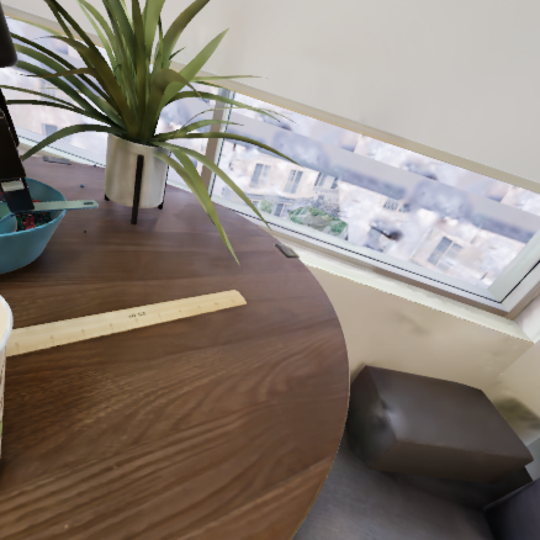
From pixel (396, 303), how far is pixel (4, 266)? Report lengths in inches. Roughly is fine. Say it as you would aloud. Forty-two inches.
How far off is the potted green plant seen at (131, 153) from whoever took this picture? Report lengths in inches. Roughly is fine. Say it as you would aloud. Seventeen inches.
Find the depth of the yellow wooden ruler seen at (64, 334). Report lengths in inches. Roughly is fine. Say it as you would aloud. Ten inches.
Who is nearer to the camera, the blue bowl seen at (31, 242) or pixel (121, 69)? The blue bowl seen at (31, 242).
Can you tell me which is farther away, pixel (518, 387) or pixel (4, 266)? Pixel (518, 387).
Which is the more faraway one, pixel (101, 469) or pixel (482, 524)? Pixel (482, 524).
